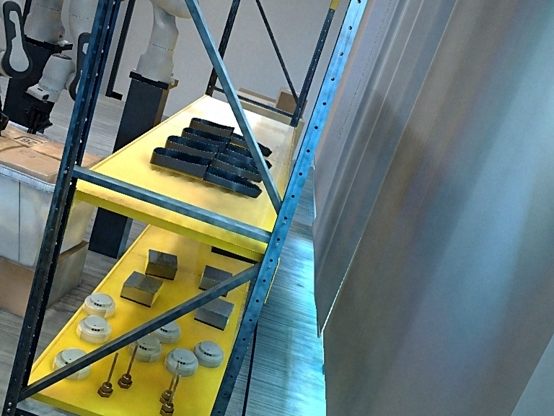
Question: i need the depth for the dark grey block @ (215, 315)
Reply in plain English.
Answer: I'd say 2.03 m.

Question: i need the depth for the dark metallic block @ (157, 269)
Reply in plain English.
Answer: I'd say 2.23 m.

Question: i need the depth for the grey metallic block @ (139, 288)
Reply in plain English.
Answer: I'd say 2.01 m.

